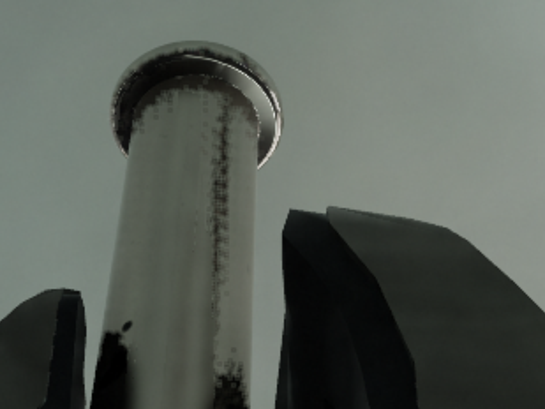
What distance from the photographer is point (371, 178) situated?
0.255 metres

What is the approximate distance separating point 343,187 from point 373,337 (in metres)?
0.171

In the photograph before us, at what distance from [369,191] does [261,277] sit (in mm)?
29

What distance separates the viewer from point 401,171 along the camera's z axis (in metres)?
0.254

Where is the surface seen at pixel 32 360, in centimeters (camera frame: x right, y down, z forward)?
(-1.8, 1.2, 10.8)

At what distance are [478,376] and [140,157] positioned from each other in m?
0.062

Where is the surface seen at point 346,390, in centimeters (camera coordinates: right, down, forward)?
(0.5, 1.2, 9.0)

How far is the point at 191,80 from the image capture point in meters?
0.145

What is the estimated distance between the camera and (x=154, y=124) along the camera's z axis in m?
0.141

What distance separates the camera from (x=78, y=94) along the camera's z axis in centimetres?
24.2

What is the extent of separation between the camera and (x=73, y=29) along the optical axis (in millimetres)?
234

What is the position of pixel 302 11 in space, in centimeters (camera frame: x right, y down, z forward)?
(0.5, -3.2, 23.2)

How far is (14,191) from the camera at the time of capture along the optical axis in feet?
0.840

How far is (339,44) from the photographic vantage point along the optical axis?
0.775 feet

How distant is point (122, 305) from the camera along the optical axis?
0.401 feet
